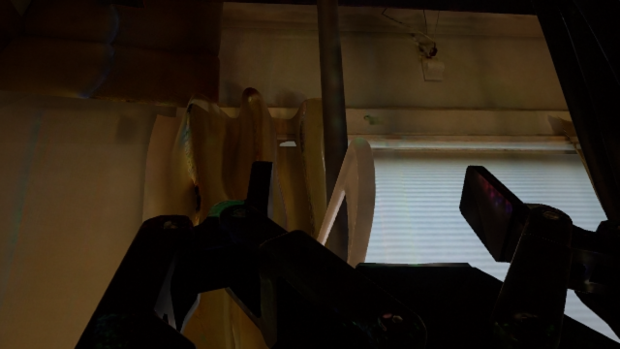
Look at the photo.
estimated 3D distance, the surface at column 600, row 130 to the surface at column 293, row 166 = 93cm
the surface at column 391, row 21 z-depth = 182cm
sensor-to-surface at column 263, row 253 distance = 10cm
true distance the surface at column 561, row 289 to the surface at column 263, row 253 = 7cm
depth at the surface at column 600, row 130 = 58cm
larger camera distance the surface at column 293, row 166 or the surface at column 400, row 276 = The surface at column 293, row 166
